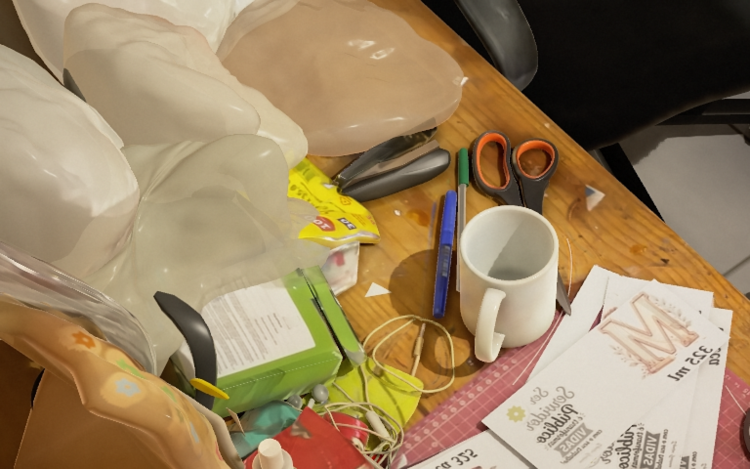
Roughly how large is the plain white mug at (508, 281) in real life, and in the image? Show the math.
True span ≈ 12.4 cm
Edge pixels: (508, 205), (508, 347)
Span in the image = 347 - 205 = 142 px
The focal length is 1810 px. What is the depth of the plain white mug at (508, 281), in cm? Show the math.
Depth = focal length * true span / span in the image = 1810 * 12.4 / 142 = 158.1 cm
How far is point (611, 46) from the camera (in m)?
2.102
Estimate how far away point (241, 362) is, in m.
1.495
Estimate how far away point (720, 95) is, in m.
2.132
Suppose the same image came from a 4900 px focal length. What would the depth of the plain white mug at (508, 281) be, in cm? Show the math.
Depth = focal length * true span / span in the image = 4900 * 12.4 / 142 = 427.9 cm
